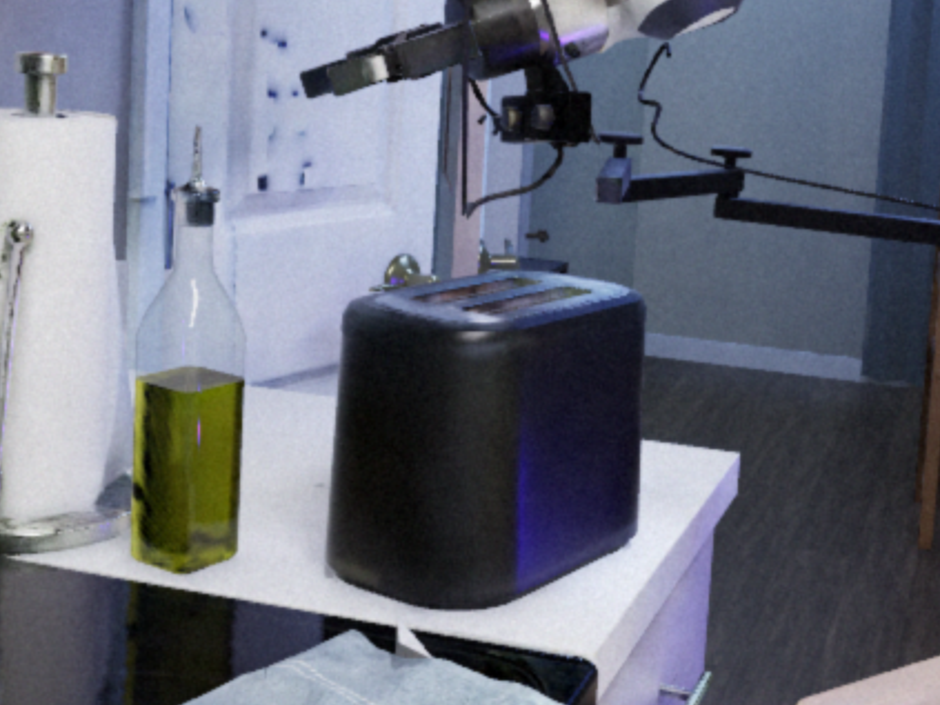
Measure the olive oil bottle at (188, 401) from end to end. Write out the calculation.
Real size ≈ 23.4 cm
Endpoints: (182, 573), (195, 227)
Size in pixels = √((195 − 182)² + (573 − 227)²) = 346 px
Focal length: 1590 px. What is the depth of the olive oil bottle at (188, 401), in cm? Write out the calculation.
Distance = focal length × real size ÷ size in pixels = 1590 × 23.4 ÷ 346 = 107.5 cm
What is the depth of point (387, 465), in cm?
104.8
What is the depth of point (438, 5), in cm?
203.3
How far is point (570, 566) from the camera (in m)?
1.11
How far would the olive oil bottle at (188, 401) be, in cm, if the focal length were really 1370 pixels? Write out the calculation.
Distance = focal length × real size ÷ size in pixels = 1370 × 23.4 ÷ 346 = 92.7 cm
